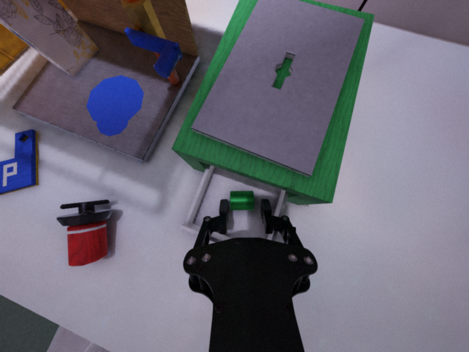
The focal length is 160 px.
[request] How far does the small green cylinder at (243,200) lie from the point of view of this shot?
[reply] 17.2 centimetres.
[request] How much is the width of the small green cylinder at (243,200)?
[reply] 2.7 centimetres wide.
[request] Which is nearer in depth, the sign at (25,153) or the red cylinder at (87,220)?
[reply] The red cylinder is nearer.
